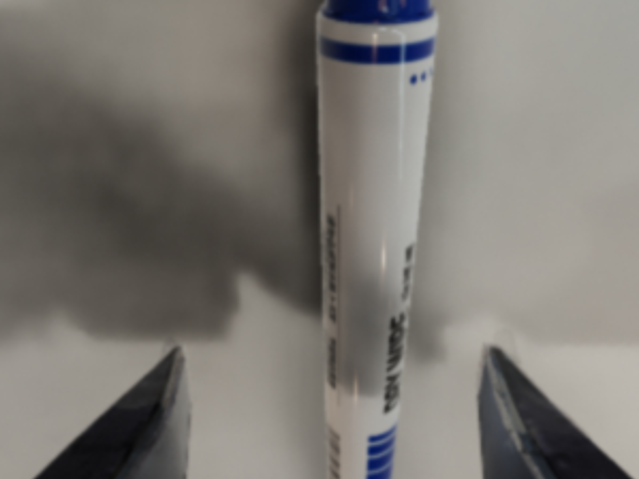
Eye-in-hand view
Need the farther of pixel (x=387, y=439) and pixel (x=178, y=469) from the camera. pixel (x=387, y=439)
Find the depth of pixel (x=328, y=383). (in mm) 104
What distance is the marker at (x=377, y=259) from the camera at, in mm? 84
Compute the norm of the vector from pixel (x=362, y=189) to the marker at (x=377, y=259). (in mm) 12
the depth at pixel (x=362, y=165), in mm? 76
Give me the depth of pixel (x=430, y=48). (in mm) 71
